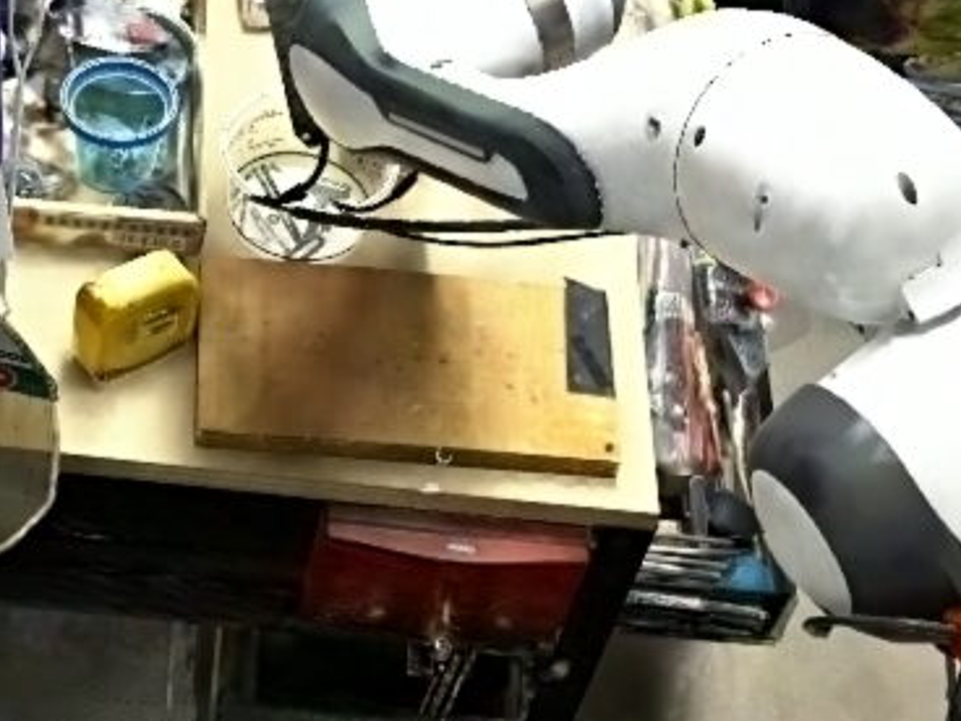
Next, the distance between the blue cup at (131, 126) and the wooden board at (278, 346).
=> 0.7 ft.
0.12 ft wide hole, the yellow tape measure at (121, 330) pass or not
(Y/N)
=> N.
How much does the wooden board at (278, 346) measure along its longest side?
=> 0.9 ft.
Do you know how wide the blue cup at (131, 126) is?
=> 0.2 ft.
